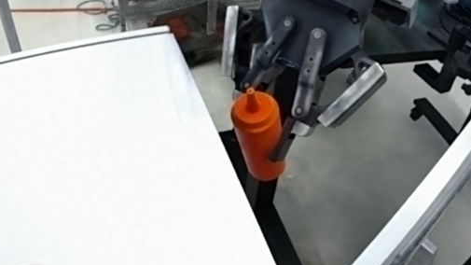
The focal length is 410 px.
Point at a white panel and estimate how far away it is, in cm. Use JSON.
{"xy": [405, 231], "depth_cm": 14.6}
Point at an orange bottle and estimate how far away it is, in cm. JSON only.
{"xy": [260, 131], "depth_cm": 27.9}
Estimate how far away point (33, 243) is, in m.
0.18
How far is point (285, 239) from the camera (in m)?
1.04
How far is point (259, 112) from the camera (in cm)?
27.8
